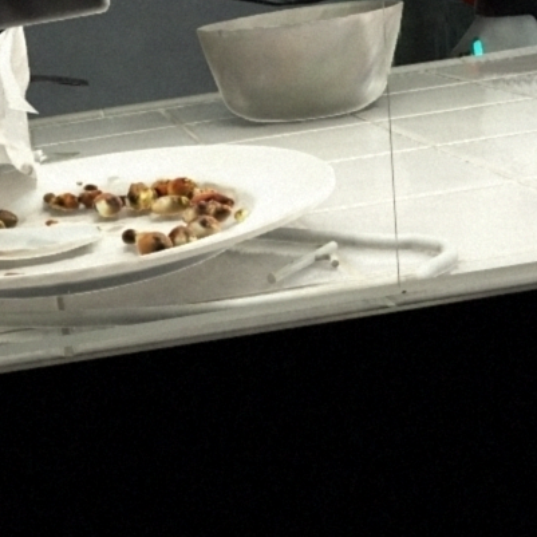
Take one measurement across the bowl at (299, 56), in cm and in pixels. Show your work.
Actual size ~ 12.3 cm
Edge pixels: (214, 76), (393, 50)
Size in pixels = sqrt((393 - 214)**2 + (76 - 50)**2) = 181 px
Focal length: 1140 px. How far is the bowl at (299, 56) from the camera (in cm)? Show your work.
Distance from the camera = focal length * actual size / size in pixels = 1140 * 12.3 / 181 = 77.5 cm
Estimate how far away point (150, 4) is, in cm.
219.4
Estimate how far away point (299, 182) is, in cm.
46.7
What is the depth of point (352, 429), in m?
0.41
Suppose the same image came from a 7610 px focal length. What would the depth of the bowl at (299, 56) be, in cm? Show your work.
Distance from the camera = focal length * actual size / size in pixels = 7610 * 12.3 / 181 = 517.1 cm
